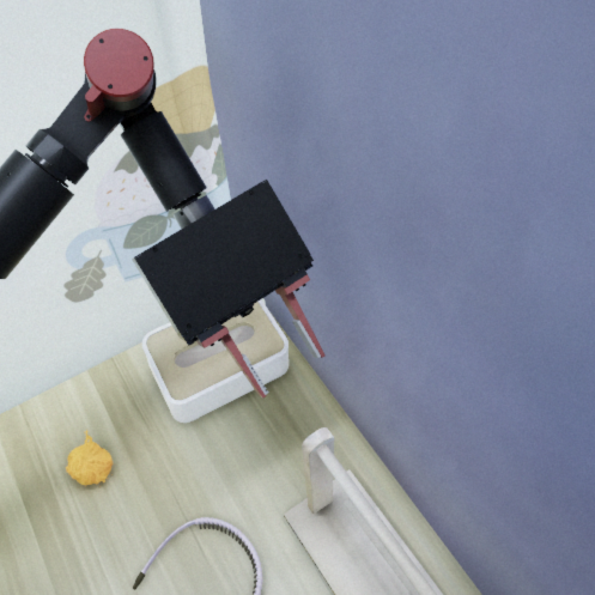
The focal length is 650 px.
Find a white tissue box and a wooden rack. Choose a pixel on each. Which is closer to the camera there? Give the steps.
White tissue box: pixel (220, 395), depth ≈ 87.9 cm
Wooden rack: pixel (370, 566), depth ≈ 75.3 cm
Comparison: 75.3 < 87.9
Answer: wooden rack
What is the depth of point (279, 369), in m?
0.909
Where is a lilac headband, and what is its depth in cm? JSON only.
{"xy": [244, 538], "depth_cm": 77.4}
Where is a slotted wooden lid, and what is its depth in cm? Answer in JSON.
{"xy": [162, 356], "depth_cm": 89.4}
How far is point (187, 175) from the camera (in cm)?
57.7
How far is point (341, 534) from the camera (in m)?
0.777
